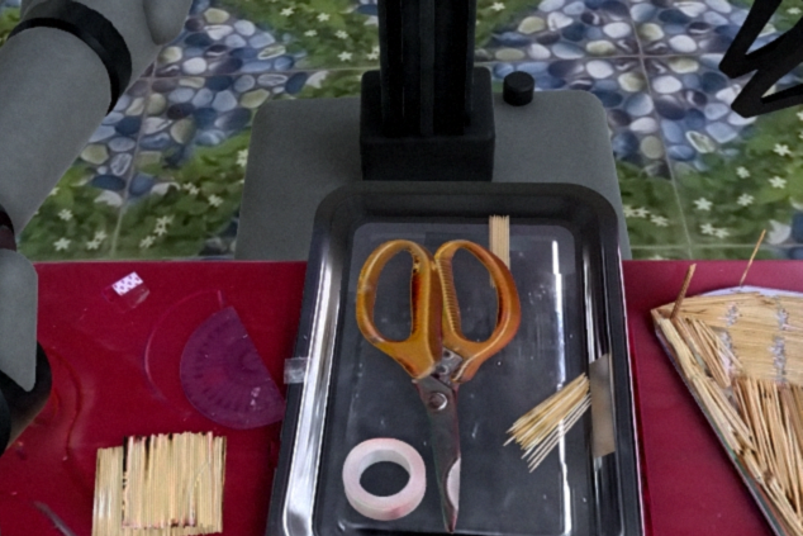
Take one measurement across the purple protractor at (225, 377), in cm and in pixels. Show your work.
Actual size ≈ 5.6 cm
Endpoints: (188, 399), (261, 358)
Size in pixels = √((261 − 188)² + (399 − 358)²) = 84 px
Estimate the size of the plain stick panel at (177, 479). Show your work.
Actual size ≈ 5.8 cm
Endpoints: (122, 481), (214, 479)
Size in pixels = √((214 − 122)² + (481 − 479)²) = 92 px
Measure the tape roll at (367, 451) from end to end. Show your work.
Actual size ≈ 5.0 cm
Endpoints: (384, 437), (384, 520)
Size in pixels = 520 − 437 = 83 px
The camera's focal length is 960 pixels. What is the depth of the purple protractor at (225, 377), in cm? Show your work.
Depth = focal length × actual size / size in pixels = 960 × 5.6 / 84 = 64.0 cm
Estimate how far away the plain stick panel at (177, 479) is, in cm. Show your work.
Depth = focal length × actual size / size in pixels = 960 × 5.8 / 92 = 60.5 cm
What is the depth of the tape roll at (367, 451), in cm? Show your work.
Depth = focal length × actual size / size in pixels = 960 × 5.0 / 83 = 57.8 cm
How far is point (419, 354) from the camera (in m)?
0.624
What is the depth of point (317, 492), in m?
0.589
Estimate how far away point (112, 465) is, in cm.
61.4
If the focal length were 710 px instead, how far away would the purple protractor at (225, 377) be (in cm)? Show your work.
Depth = focal length × actual size / size in pixels = 710 × 5.6 / 84 = 47.3 cm
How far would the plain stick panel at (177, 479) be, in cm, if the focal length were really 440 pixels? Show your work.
Depth = focal length × actual size / size in pixels = 440 × 5.8 / 92 = 27.7 cm
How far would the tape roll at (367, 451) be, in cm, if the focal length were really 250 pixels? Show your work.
Depth = focal length × actual size / size in pixels = 250 × 5.0 / 83 = 15.1 cm
